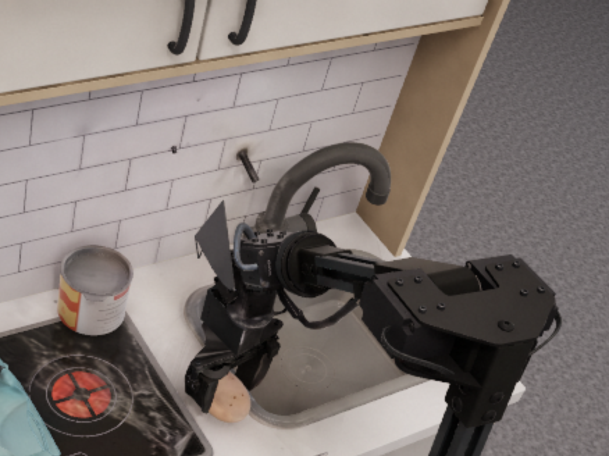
Can the hand, opened 8.9 cm, get around the can seen at (81,284)?
(a) Yes
(b) No
a
For this image, determine the depth of the can seen at (81,284).
(a) 98.8 cm
(b) 46.5 cm
a
